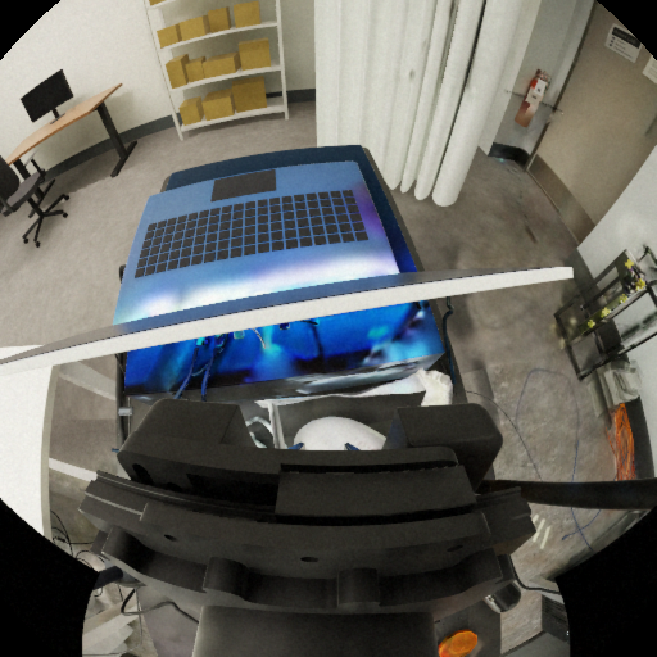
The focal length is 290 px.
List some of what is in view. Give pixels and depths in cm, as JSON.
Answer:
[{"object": "laptop", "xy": [279, 271], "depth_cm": 35.6}]

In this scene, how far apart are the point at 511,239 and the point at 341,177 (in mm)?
1627

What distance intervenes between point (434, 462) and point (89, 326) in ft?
6.064

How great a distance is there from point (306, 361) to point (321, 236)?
0.167 meters

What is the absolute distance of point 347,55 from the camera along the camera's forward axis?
0.922 meters

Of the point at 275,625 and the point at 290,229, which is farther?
the point at 290,229

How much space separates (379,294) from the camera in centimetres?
9.4

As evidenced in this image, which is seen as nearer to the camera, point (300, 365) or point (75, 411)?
point (300, 365)

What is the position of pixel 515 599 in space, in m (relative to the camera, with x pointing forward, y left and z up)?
(0.222, -0.265, -0.385)

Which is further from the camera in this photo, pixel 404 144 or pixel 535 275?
pixel 404 144

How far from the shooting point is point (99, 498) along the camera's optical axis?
0.035m

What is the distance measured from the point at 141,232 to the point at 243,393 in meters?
0.312

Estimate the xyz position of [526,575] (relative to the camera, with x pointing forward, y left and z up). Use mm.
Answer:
(757, -896, -1116)

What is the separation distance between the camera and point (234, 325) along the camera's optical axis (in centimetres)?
9.0

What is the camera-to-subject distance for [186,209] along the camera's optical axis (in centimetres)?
41.2

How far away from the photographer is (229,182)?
438 millimetres

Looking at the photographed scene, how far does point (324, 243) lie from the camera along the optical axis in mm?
374

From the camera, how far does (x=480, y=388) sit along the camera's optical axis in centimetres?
115.7
